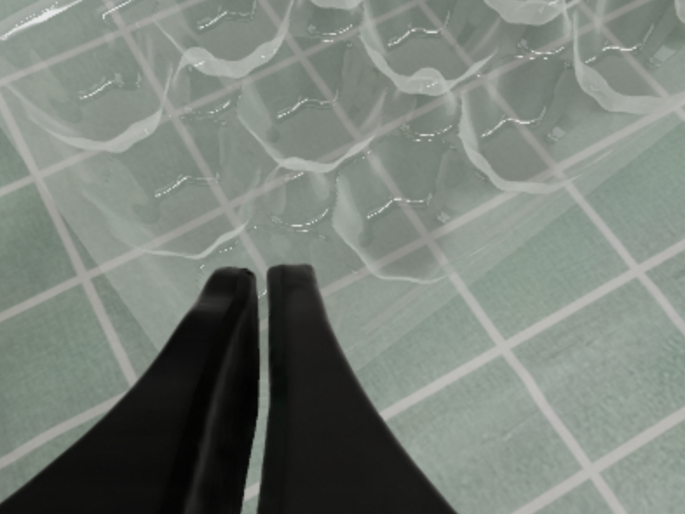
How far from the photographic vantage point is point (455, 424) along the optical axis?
0.190m

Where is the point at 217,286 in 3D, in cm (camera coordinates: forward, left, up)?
(10.0, 1.8, -0.4)

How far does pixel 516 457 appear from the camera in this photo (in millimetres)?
188

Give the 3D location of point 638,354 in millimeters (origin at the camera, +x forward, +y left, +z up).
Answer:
(200, -82, -27)

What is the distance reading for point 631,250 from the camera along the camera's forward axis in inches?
8.40

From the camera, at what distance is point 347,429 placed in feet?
0.235

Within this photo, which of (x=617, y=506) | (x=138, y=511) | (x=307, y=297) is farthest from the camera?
(x=617, y=506)

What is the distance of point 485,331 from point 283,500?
14.9cm

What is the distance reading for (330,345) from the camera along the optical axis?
8.6 centimetres

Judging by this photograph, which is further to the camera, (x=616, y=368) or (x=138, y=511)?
(x=616, y=368)

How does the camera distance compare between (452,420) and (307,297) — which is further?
(452,420)

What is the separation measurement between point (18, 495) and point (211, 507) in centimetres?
2.1

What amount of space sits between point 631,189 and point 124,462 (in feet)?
0.638

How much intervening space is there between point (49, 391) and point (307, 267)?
0.119 metres

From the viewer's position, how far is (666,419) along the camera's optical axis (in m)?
0.191

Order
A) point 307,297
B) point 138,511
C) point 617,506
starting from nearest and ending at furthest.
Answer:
point 138,511, point 307,297, point 617,506

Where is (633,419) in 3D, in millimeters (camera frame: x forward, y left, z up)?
(191, -77, -43)

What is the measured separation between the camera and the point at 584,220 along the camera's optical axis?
217 millimetres

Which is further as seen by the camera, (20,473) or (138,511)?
(20,473)

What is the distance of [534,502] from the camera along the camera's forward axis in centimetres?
18.2

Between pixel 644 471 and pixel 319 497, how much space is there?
0.497 ft

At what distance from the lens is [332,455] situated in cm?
6.7

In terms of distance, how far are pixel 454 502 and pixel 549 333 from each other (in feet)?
0.180
